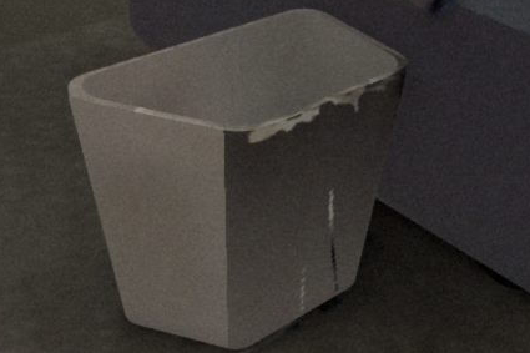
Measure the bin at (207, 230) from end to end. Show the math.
True size ≈ 25.8 cm
Edge pixels: (101, 222), (387, 147)
Apparent size = √((387 - 101)² + (222 - 147)²) = 296 px
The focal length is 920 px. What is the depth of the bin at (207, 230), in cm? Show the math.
Distance from the camera = focal length × true size / apparent size = 920 × 25.8 / 296 = 80.2 cm
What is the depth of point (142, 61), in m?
0.774
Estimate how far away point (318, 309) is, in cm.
89.5
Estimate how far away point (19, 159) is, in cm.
106.9
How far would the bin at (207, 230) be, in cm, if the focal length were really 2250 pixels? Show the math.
Distance from the camera = focal length × true size / apparent size = 2250 × 25.8 / 296 = 196.1 cm
